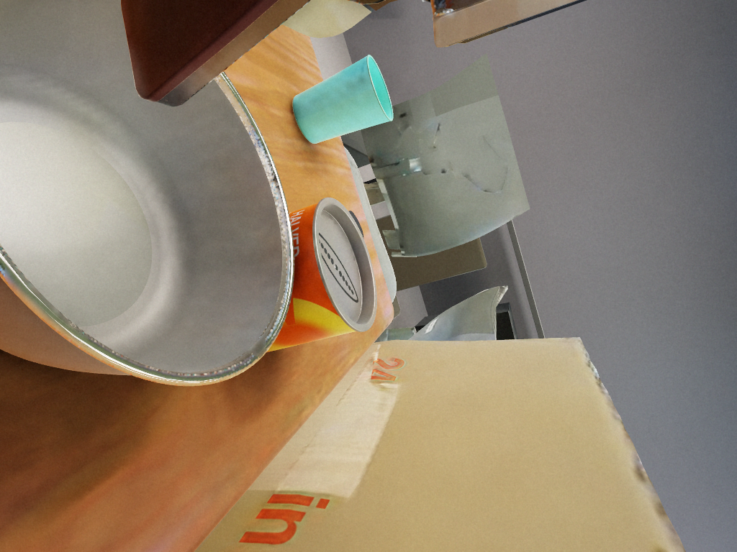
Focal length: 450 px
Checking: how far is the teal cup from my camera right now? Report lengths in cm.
33.6
